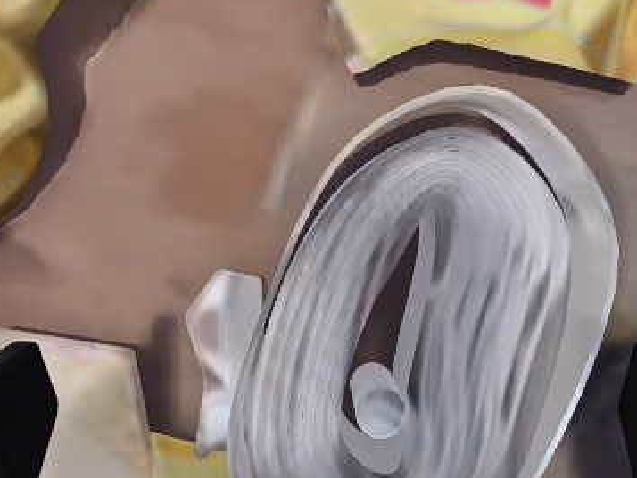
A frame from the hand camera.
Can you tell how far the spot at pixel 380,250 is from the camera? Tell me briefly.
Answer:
0.135 metres or so.
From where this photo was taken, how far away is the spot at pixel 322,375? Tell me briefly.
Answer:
That's 0.139 metres.
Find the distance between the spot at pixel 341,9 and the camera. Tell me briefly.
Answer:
I'd estimate 0.135 metres.
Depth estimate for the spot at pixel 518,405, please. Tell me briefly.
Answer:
The spot at pixel 518,405 sits about 0.138 metres away.
